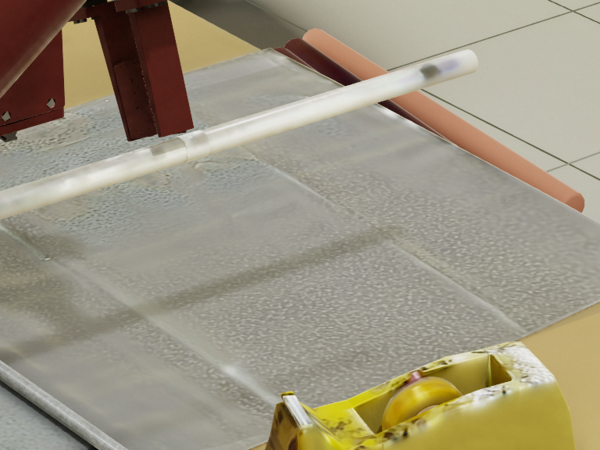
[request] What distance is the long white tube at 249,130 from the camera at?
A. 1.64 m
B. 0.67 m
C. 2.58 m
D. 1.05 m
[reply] A
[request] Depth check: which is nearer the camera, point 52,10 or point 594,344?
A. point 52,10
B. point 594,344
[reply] A
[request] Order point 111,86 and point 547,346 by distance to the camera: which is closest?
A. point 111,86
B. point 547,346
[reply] B
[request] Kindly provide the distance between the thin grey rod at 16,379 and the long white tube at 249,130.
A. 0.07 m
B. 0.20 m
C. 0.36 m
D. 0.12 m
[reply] B
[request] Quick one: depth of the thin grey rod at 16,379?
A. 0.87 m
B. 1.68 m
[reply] B
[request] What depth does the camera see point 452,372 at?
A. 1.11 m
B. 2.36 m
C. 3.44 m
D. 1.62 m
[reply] D
